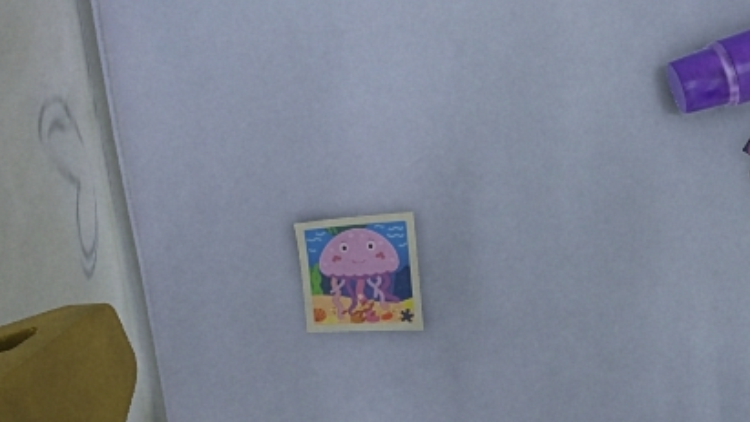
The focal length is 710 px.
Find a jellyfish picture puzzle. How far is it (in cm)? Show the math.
Pixel: (375, 265)
Opposite edges: (303, 281), (417, 270)
Apparent size = √((417 - 303)² + (281 - 270)²) = 115 px
Physical size ≈ 6.6 cm
Depth = focal length · physical size / apparent size = 710 · 6.6 / 115 = 40.7 cm
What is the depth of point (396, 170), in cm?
40.5
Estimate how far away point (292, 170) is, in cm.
40.9
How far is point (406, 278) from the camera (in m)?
0.407
